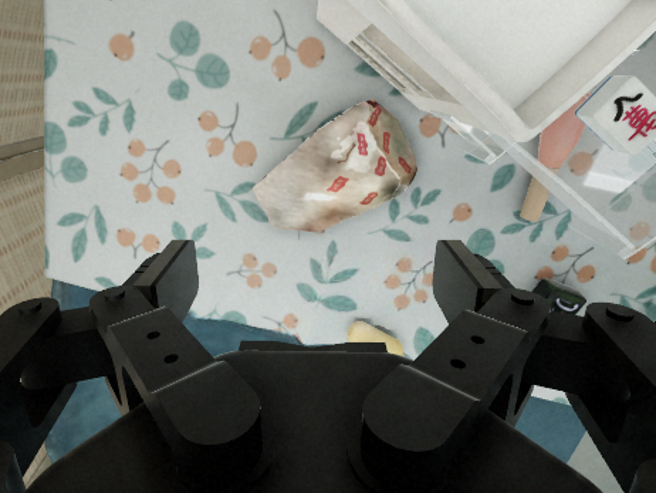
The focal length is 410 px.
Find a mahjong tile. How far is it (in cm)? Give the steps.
Location: (628, 105)
Edge pixels: (597, 88), (651, 142)
Apparent span = √((651 - 597)² + (142 - 88)²) = 76 px
Real span ≈ 4.8 cm
Distance = focal length × real span / apparent span = 410 × 4.8 / 76 = 25.9 cm
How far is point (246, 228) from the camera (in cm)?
45.9
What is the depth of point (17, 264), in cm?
63.7
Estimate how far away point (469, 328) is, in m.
0.079
